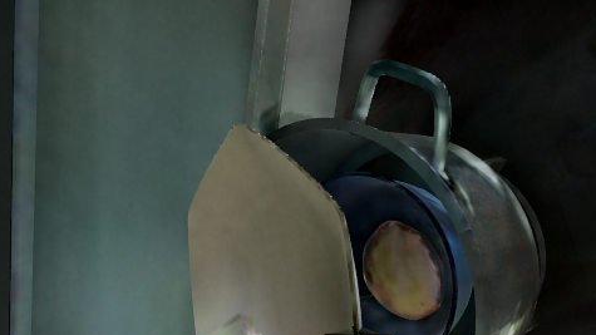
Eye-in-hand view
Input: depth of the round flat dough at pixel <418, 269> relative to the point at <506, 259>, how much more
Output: 0.102 m.
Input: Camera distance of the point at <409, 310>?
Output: 0.425 m.
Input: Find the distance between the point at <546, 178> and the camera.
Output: 0.440 m.
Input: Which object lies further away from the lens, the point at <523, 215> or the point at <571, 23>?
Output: The point at <571, 23>.
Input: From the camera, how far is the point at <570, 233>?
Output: 0.426 m.
